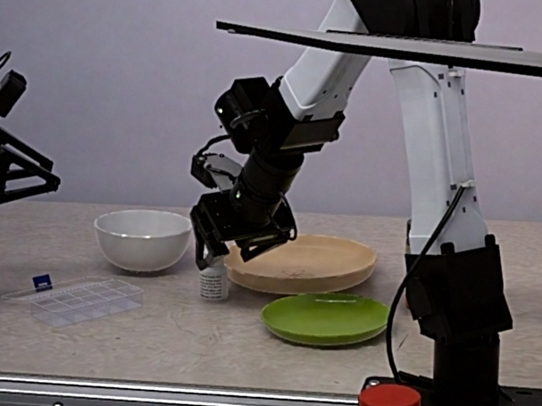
distance camera the green plate at pixel (328, 327)

about 1.63 m

Say the depth of the white bowl at pixel (165, 237).

about 1.80 m

camera to the small white pill bottle at pixel (212, 290) distance pls

about 1.73 m

The surface at (423, 85) or the clear plastic pill container at pixel (85, 307), which one's closer?

the surface at (423, 85)

